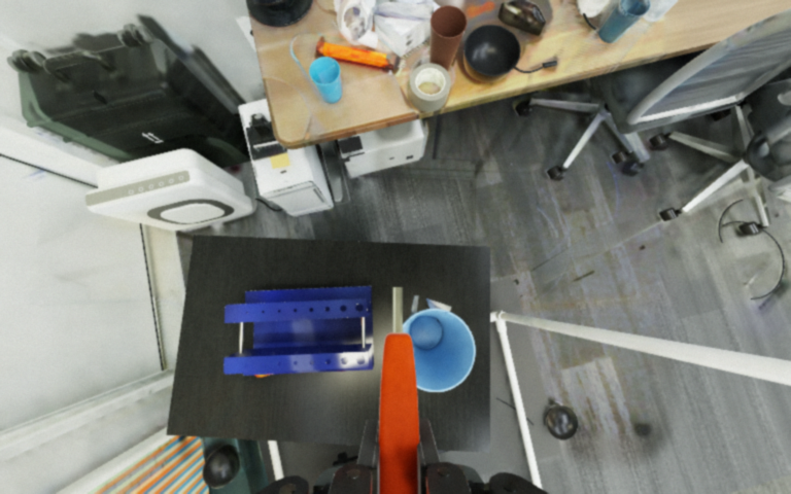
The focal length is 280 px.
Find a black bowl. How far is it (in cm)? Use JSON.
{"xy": [496, 41], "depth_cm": 77.5}
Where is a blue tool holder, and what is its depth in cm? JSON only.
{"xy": [313, 344], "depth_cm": 44.3}
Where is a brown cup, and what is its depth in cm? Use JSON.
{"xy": [442, 43], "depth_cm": 68.0}
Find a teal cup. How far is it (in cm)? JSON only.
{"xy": [618, 19], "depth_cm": 73.9}
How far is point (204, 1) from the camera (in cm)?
95.6
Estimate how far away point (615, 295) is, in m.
1.394
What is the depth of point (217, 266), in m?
0.461
